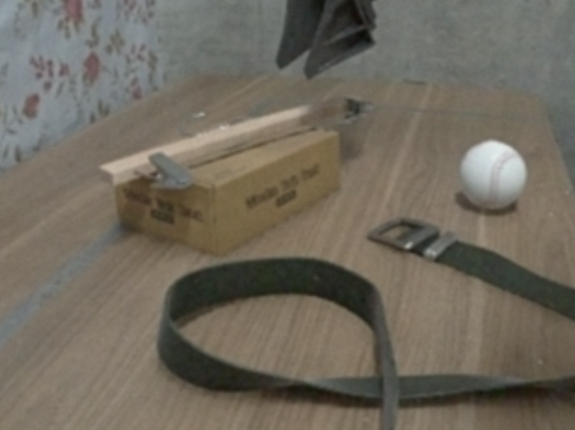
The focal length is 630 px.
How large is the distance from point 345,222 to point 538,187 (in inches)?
10.02

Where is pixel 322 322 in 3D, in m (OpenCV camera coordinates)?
(0.026, 0.080, 0.466)

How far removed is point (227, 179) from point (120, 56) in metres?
0.69

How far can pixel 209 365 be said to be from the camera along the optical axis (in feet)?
1.24

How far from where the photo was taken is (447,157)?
0.81 metres

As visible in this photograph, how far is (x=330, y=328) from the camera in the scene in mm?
459

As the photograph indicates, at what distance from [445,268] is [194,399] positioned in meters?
0.25

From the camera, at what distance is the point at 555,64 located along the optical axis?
1141 mm

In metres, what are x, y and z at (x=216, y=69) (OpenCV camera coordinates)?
(-0.156, -0.316, 1.354)

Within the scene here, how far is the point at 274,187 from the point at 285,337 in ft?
0.64

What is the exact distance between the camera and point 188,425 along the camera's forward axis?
0.37 metres

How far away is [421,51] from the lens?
1.21 meters

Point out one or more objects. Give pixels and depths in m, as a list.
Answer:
- white baseball (492, 166): 0.610 m
- wooden hanger (209, 140): 0.621 m

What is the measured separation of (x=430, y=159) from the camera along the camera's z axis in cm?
80.1

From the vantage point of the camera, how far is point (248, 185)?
576 millimetres
